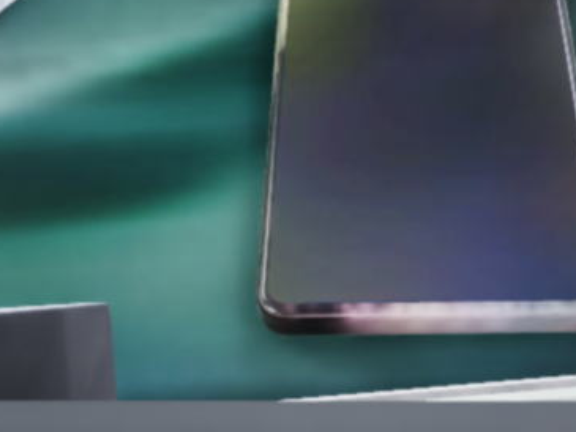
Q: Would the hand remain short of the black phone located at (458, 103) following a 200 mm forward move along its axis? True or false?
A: False
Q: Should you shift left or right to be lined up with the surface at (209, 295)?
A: left
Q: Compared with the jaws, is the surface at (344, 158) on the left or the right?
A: left
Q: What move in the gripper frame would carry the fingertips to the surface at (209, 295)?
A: 49 mm left, 28 mm down and 83 mm forward
